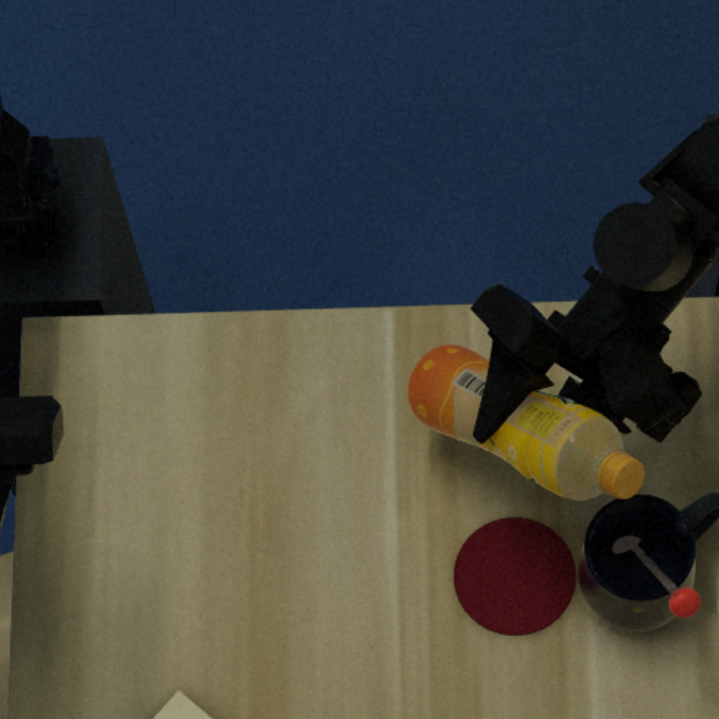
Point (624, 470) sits 1.96 m from the camera.
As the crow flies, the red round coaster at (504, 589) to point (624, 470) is 0.21 m.
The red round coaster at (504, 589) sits 2.13 m from the camera.
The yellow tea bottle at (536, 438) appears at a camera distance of 1.99 m.
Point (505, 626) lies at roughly 2.12 m from the camera.
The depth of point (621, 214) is 1.94 m.
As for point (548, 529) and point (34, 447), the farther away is point (548, 529).
